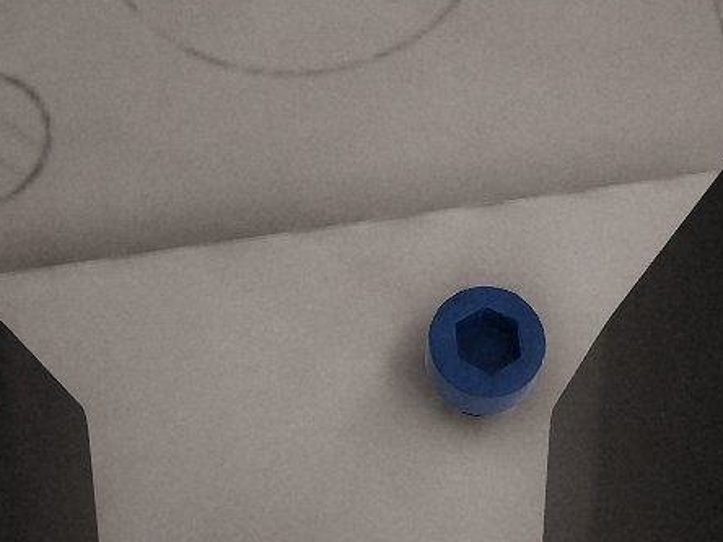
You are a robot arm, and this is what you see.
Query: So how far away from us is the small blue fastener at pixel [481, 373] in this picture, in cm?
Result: 12.2 centimetres
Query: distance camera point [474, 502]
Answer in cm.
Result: 13.2 centimetres
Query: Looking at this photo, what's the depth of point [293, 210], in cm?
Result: 16.1 centimetres
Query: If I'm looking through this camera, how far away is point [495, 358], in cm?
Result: 12.8 centimetres
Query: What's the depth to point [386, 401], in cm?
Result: 13.6 centimetres
